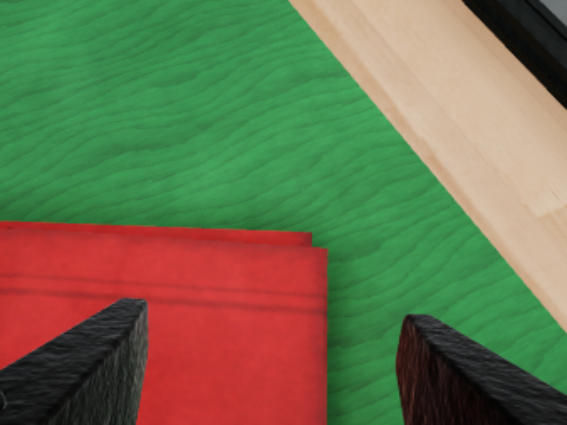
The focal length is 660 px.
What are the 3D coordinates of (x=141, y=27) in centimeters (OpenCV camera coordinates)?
(-4.8, -6.1, 22.5)

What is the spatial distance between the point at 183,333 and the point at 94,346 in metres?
0.072

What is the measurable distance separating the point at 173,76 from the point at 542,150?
0.209 metres

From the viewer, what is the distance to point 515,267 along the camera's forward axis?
30.4 centimetres

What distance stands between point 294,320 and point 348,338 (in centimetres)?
2.0

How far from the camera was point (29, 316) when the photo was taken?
0.151 m

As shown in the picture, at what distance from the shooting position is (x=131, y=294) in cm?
15.6

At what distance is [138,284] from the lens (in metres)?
0.157

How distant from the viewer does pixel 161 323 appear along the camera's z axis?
0.499 feet

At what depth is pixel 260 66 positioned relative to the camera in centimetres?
21.8

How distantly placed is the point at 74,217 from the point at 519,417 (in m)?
0.142

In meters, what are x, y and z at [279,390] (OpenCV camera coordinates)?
(-0.001, 0.040, 0.145)

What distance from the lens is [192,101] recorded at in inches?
8.19

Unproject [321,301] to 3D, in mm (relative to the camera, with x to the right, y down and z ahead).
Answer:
(9, 22, 158)

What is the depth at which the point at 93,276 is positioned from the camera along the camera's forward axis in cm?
15.8

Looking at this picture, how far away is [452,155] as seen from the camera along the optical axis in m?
0.337
